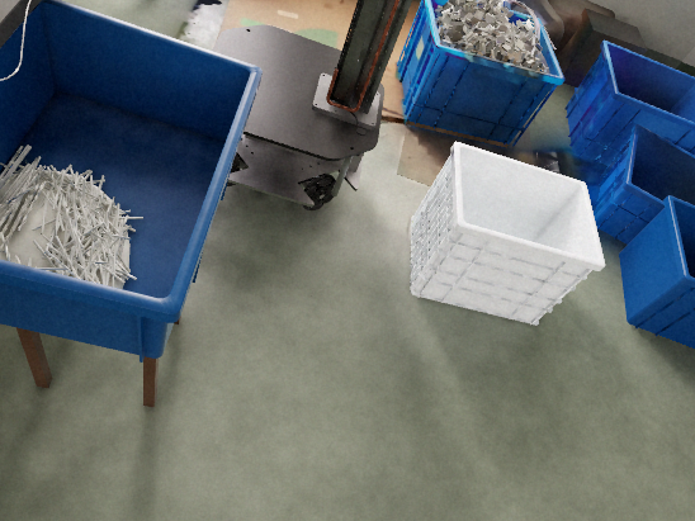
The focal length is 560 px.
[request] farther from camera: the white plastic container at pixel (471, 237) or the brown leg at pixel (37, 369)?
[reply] The white plastic container
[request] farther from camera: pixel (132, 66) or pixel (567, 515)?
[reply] Pixel (567, 515)
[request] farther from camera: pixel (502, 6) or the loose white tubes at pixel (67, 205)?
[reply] Pixel (502, 6)
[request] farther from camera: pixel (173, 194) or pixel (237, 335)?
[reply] Pixel (237, 335)
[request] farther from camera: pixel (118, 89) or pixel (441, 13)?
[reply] Pixel (441, 13)
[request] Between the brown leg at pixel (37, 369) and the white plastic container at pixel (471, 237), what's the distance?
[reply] 1.11 m
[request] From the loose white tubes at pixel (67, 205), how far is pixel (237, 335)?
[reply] 0.65 m
